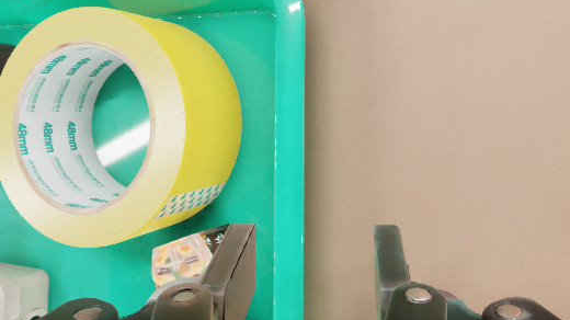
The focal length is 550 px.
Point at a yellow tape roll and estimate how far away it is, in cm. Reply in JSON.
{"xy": [75, 70], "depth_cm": 28.2}
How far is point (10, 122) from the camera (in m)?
0.27
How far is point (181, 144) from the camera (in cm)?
23.6
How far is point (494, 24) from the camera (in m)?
0.25
